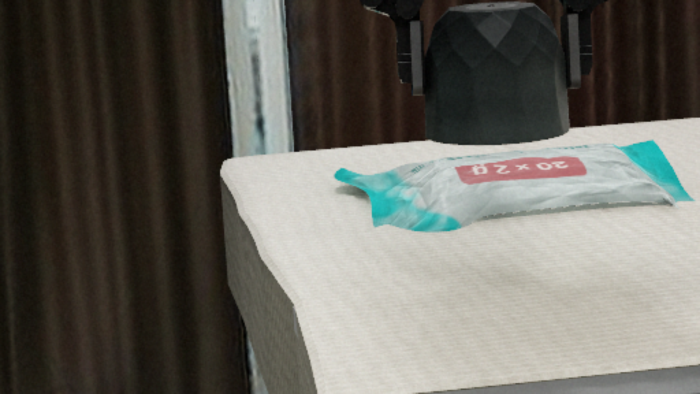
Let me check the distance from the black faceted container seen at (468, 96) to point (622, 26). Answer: about 78 centimetres
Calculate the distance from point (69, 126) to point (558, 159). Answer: about 50 centimetres
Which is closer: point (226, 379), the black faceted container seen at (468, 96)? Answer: the black faceted container seen at (468, 96)
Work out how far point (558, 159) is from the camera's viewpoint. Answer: about 122 centimetres
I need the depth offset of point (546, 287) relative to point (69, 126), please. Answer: about -56 centimetres
